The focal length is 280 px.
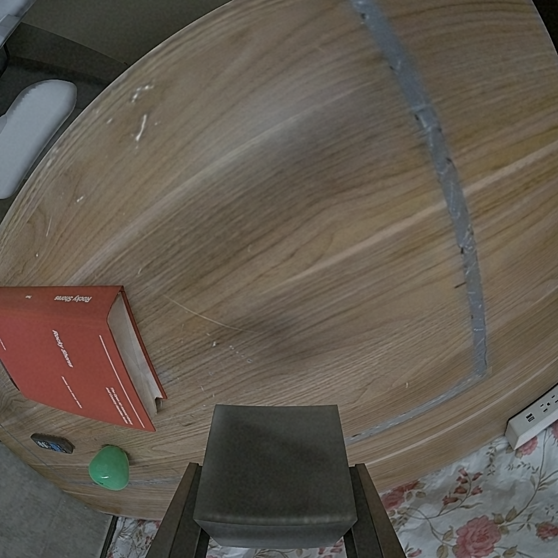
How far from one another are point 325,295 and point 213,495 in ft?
0.580

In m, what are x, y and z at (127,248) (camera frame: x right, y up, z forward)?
(-0.128, 0.025, 0.211)

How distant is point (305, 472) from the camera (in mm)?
84

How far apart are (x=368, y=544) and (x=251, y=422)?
0.068 m

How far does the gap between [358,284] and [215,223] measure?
124 mm

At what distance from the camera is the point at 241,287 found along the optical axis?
0.226 meters

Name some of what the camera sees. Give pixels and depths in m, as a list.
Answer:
- red book (87, 330): 0.201 m
- tv remote (66, 447): 0.357 m
- small grey block (276, 460): 0.089 m
- white power outlet box (517, 424): 0.321 m

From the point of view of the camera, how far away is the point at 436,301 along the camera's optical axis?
23.3 cm

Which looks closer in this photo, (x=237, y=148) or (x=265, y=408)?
(x=265, y=408)

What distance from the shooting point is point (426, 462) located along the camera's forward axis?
0.379m

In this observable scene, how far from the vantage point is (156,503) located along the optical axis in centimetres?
48.3

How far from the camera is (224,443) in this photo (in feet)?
0.313

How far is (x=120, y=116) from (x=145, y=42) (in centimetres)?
107.9

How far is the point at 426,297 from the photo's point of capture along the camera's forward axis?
231 millimetres

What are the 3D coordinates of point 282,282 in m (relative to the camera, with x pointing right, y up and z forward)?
(0.003, -0.003, 0.224)

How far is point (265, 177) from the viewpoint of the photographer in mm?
189

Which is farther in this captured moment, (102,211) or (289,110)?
(102,211)
